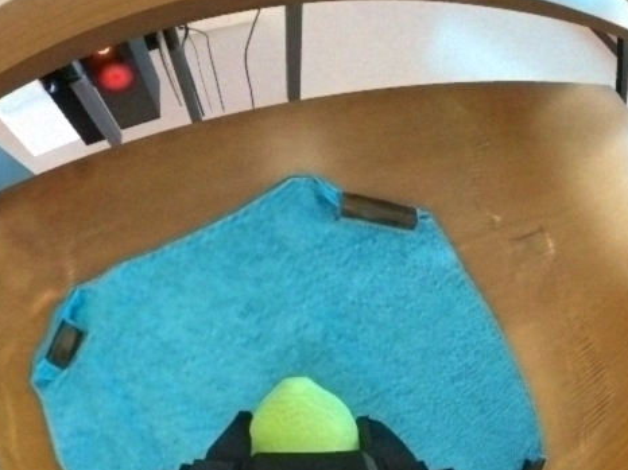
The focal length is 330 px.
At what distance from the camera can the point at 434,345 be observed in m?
0.181

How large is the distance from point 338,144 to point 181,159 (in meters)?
0.115

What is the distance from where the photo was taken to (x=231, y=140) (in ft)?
0.756

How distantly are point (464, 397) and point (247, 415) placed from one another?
130 mm

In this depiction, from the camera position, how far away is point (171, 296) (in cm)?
18.2

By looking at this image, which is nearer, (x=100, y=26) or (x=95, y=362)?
(x=100, y=26)

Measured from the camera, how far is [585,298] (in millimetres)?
199

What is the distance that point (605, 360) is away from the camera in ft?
0.589

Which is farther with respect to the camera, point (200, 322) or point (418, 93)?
point (418, 93)

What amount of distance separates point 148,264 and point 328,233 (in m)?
0.114

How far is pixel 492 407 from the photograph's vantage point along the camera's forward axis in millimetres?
166

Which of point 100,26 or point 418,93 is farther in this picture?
point 418,93

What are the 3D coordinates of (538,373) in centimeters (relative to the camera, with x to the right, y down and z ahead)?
(15.3, 9.3, 17.7)

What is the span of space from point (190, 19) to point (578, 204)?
320mm

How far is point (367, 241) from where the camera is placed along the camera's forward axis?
0.204 m

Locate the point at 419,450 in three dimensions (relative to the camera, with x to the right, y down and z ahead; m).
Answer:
(0.062, 0.122, 0.156)

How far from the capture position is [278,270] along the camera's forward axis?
0.634ft

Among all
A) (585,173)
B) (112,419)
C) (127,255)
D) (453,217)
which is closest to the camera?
(112,419)

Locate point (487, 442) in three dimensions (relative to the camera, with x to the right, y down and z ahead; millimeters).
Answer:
(108, 126, 157)

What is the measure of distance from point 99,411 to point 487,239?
276mm

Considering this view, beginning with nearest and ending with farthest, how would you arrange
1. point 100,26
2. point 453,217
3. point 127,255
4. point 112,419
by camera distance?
point 100,26
point 112,419
point 127,255
point 453,217

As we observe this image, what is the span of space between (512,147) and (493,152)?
26mm

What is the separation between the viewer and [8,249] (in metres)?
0.185
